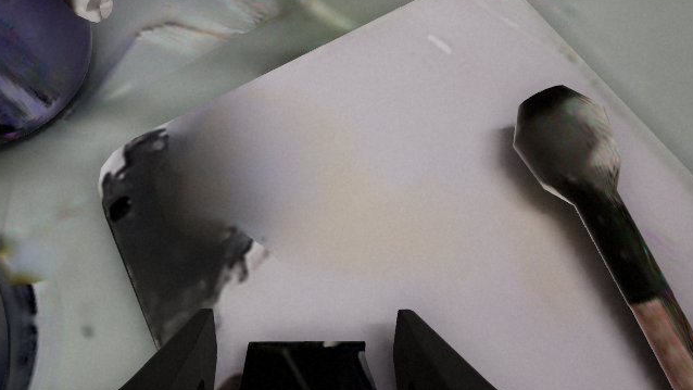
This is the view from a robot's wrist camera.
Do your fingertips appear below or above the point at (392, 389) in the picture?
Above.
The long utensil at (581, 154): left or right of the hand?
Right.
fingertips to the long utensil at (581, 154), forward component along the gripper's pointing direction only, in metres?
~0.022 metres.
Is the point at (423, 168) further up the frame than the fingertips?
Yes.
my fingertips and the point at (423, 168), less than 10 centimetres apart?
Yes.
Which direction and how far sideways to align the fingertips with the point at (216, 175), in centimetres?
2.4 centimetres to the left.
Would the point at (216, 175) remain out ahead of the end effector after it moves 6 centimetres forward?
No.
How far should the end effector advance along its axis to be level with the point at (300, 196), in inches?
~1.3 inches.
